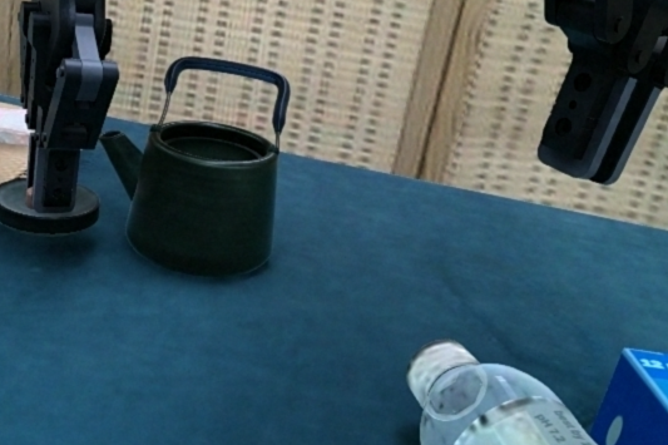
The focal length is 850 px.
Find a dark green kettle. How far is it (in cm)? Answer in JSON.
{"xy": [222, 174], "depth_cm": 46.1}
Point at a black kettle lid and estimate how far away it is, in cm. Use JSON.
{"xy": [15, 197], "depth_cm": 46.8}
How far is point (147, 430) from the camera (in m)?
0.35
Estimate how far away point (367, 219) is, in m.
0.61
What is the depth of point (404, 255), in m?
0.56
